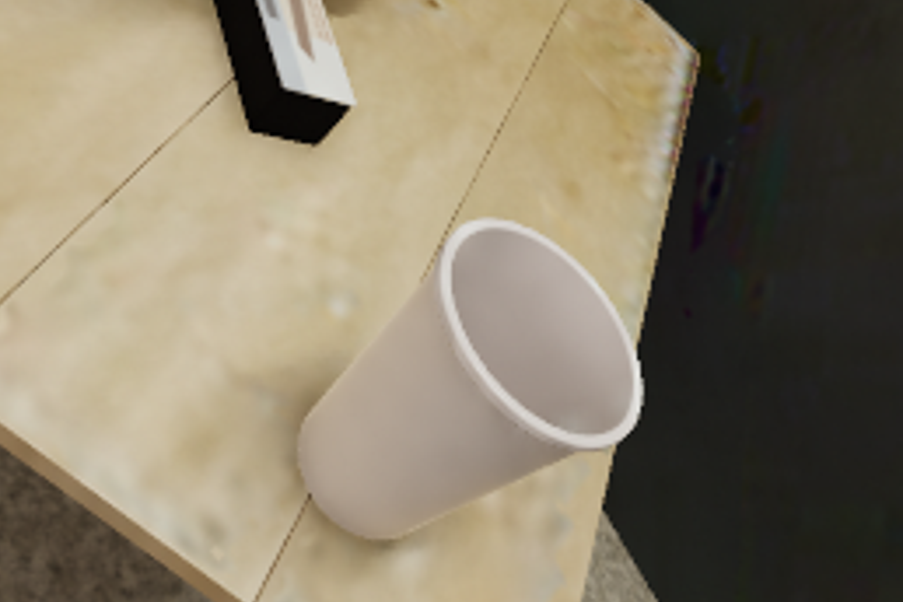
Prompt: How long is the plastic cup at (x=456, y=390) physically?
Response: Roughly 149 mm

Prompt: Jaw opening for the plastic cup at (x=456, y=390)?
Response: Roughly 84 mm

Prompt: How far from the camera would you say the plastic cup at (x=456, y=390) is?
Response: Roughly 385 mm

